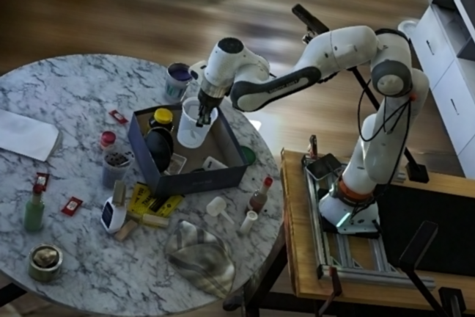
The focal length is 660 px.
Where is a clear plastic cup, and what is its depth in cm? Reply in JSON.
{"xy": [107, 171], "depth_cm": 196.5}
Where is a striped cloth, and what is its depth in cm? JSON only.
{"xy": [211, 260], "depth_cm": 187.9}
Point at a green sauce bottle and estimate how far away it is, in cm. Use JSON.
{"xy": [33, 220], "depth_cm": 180.0}
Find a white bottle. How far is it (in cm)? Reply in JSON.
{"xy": [111, 225], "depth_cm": 189.4}
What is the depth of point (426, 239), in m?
1.608
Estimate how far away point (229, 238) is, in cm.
206.8
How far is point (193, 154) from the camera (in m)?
2.241
